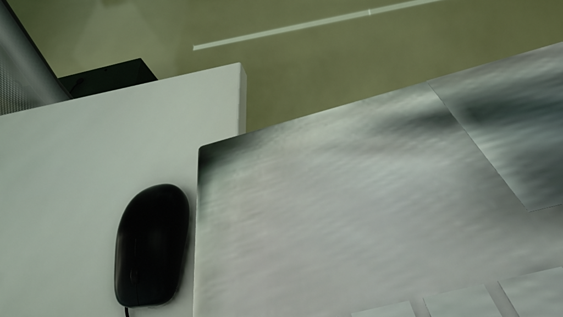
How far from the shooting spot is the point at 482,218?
0.09m

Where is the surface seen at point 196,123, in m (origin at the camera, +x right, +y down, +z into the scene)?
(-0.099, -0.040, 0.374)

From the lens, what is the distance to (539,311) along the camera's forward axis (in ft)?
0.24

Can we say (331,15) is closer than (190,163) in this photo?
No

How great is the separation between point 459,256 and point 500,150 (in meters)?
0.04

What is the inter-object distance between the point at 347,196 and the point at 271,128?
0.153 ft

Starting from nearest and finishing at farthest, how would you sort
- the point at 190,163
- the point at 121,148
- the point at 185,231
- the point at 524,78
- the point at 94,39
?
the point at 524,78, the point at 185,231, the point at 190,163, the point at 121,148, the point at 94,39

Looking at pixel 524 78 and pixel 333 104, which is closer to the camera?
pixel 524 78

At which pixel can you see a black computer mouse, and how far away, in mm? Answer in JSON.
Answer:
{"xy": [144, 236], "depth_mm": 272}

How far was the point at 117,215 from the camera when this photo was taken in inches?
13.16

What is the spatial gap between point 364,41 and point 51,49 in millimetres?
1914

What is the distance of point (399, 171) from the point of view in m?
0.11

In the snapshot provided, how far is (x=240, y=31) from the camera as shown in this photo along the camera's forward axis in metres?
1.66

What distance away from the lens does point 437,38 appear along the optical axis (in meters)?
1.32

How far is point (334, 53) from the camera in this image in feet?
4.64

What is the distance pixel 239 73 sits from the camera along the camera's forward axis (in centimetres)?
40.1

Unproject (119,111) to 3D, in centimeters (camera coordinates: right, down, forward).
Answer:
(-20.9, -6.0, 41.7)

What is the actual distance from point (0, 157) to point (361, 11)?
148.7cm
